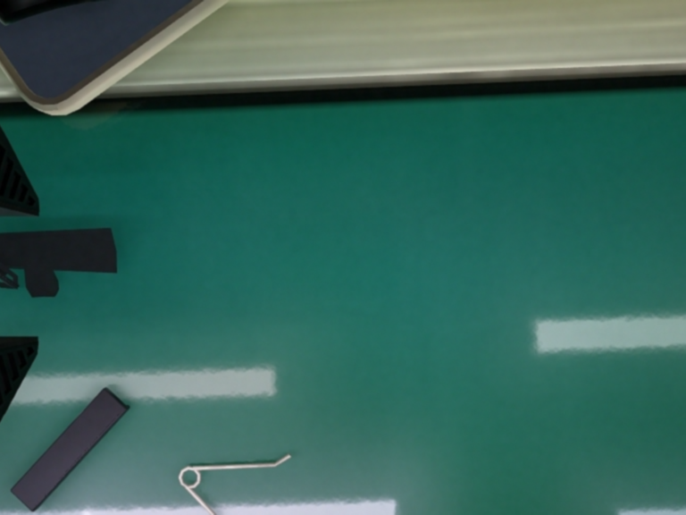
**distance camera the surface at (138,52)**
21.2 cm

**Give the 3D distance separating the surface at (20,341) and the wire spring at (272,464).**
7.6 cm

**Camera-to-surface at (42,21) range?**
21.3 cm

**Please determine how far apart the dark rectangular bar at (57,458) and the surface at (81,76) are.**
10.4 cm

